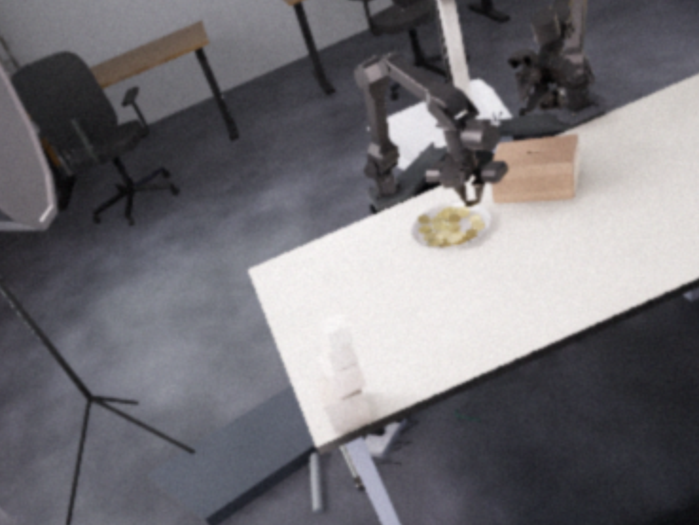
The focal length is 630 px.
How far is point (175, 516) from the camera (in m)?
2.158
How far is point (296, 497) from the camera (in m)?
2.053
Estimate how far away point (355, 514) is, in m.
1.933
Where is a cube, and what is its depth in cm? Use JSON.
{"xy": [347, 414], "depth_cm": 119.4}
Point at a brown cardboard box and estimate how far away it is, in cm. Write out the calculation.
Position in the image: (540, 171)
Opposite edges: (534, 138), (537, 200)
Size in the image = sqrt((537 - 534)^2 + (200 - 138)^2) = 62 px
Actual size: about 16.2 cm
Depth = focal length * actual size / size in the image = 630 * 16.2 / 62 = 164.6 cm
